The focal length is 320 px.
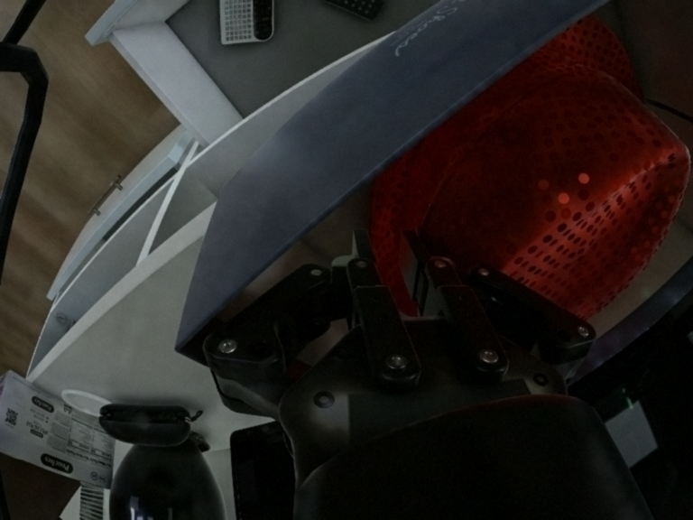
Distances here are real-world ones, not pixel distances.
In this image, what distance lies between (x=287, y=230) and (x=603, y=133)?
13.8cm

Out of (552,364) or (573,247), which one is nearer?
(552,364)

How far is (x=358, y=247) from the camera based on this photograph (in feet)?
0.47

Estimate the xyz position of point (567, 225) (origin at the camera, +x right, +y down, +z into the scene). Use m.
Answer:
(0.090, -0.014, 0.107)

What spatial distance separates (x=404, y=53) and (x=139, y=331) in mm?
315

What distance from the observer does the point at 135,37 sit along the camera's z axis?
0.29 meters

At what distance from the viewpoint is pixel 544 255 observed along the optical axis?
125 mm

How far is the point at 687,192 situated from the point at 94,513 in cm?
158.7

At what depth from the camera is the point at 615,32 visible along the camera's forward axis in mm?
123

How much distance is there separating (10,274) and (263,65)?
1.41m

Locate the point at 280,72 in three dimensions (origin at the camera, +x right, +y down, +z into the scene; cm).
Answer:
(-12.7, -35.8, 52.2)

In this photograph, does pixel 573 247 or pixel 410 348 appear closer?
pixel 410 348

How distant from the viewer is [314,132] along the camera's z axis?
10.0 centimetres

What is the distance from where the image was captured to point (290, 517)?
11.61 inches

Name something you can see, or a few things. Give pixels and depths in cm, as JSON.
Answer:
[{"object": "white round dish", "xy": [69, 396], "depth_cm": 35.4}, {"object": "black elongated case", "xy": [159, 427], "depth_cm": 33.8}]

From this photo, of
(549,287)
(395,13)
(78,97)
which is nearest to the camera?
(549,287)

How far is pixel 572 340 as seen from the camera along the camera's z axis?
0.08m

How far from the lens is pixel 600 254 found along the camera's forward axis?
5.27 inches
